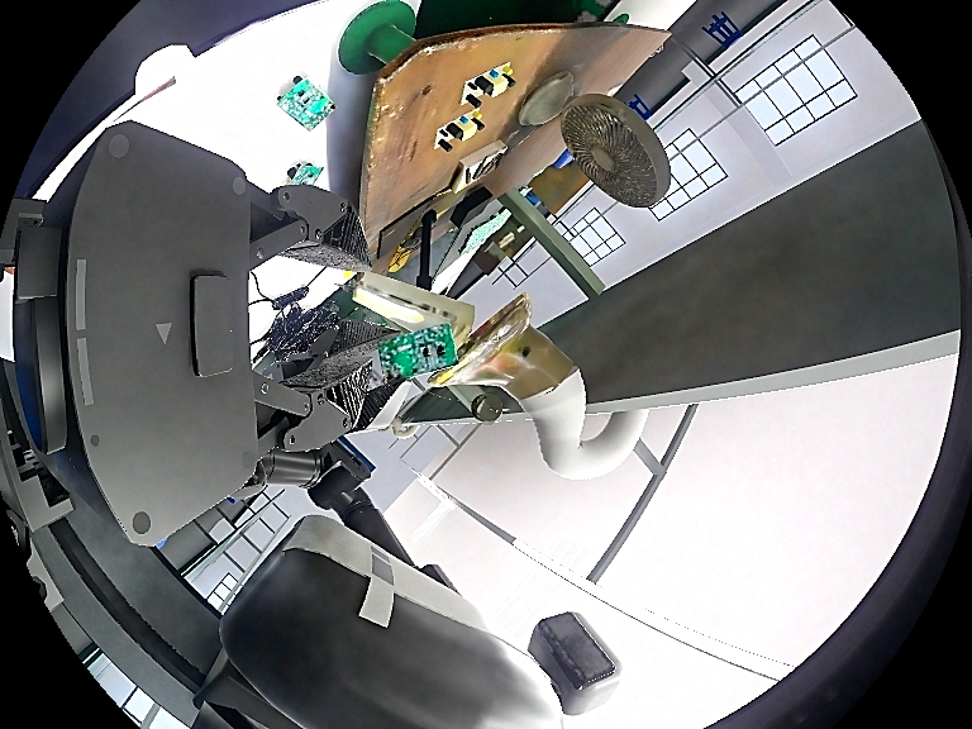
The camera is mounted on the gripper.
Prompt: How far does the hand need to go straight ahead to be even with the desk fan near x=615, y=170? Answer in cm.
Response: 22.2 centimeters

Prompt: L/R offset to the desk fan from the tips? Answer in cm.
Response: 21.2 centimeters to the right

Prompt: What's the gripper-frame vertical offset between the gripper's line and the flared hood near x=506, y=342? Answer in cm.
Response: 3.5 centimeters down

